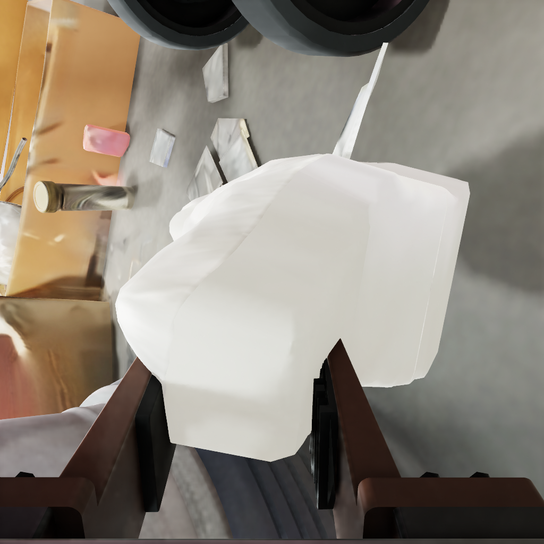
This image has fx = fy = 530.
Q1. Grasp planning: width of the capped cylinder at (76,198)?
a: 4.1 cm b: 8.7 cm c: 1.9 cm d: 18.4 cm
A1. a

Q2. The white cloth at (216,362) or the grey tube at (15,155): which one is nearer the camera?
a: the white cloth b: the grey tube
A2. a

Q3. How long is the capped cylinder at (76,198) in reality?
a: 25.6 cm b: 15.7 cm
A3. b

